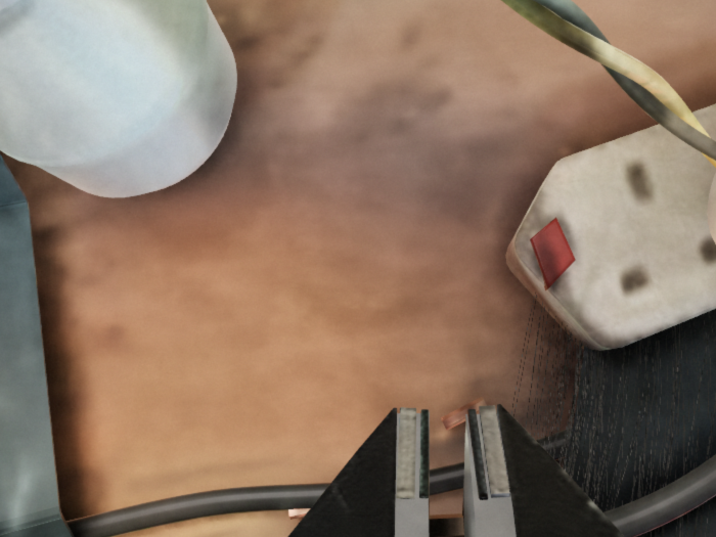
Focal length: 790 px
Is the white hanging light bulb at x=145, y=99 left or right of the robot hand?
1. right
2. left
2

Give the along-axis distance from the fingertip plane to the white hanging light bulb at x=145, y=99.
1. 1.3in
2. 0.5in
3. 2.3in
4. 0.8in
3

